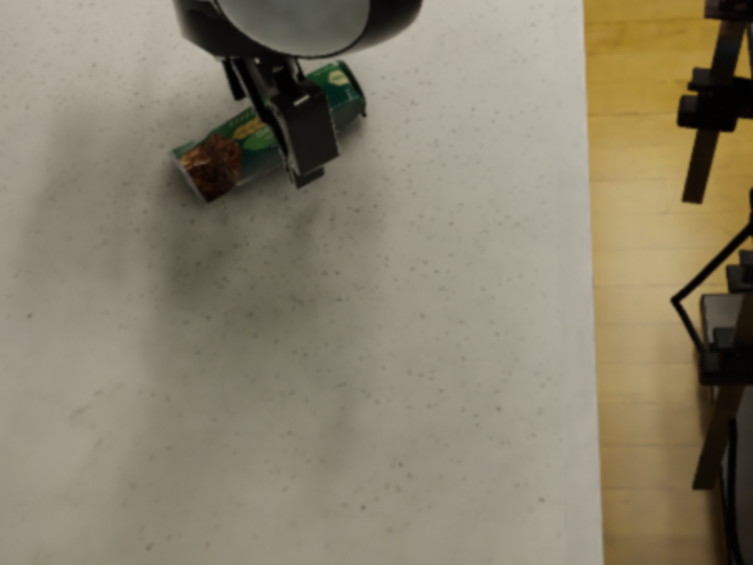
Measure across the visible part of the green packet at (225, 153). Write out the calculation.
Physical span ≈ 4.1 cm
Opposite edges: (212, 130), (242, 184)
Span in pixels = √((242 − 212)² + (184 − 130)²) = 62 px
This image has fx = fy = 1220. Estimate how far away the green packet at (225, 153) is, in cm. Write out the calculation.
Distance from the camera = focal length × physical span / span in pixels = 1220 × 4.1 / 62 = 80.7 cm
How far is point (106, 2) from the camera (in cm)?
88.2
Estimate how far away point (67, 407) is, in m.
0.725
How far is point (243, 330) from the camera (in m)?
0.734
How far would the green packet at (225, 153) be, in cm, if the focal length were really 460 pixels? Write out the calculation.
Distance from the camera = focal length × physical span / span in pixels = 460 × 4.1 / 62 = 30.4 cm
